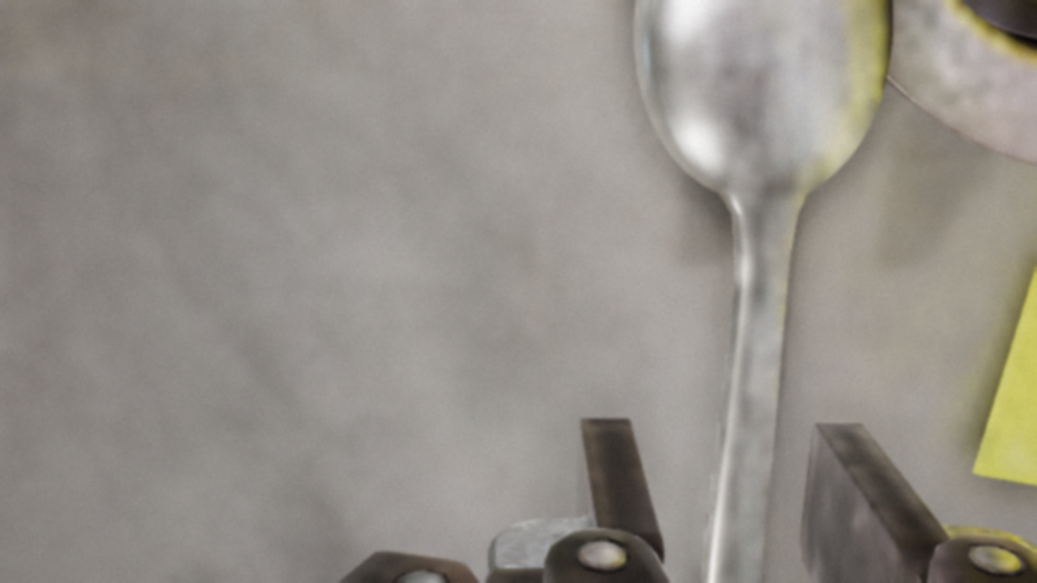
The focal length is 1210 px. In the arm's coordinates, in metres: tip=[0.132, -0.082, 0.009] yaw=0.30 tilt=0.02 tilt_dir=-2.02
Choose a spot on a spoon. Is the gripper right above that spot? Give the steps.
Spoon: at (793, 65)
Spot straight below the gripper: (683, 393)
Error right in the image ≈ 0.011 m
Error up in the image ≈ 0.056 m
Image right, in the arm's axes = (cos(yaw), sin(yaw)) = (cos(0.30), sin(0.30)) = (0.955, 0.296)
Image up, in the arm's axes = (-sin(yaw), cos(yaw)) = (-0.296, 0.955)
Move = error right * image right + error up * image up = 0.011 * (0.955, 0.296) + 0.056 * (-0.296, 0.955) = (-0.006, 0.057) m
New position = tip + move = (0.132, -0.082) + (-0.006, 0.057) = (0.126, -0.025) m
Distance to move = sqrt((-0.006)^2 + 0.057^2) = 0.057 m
Lined up (within 0.02 m)? 0.057 >= 0.02, so no
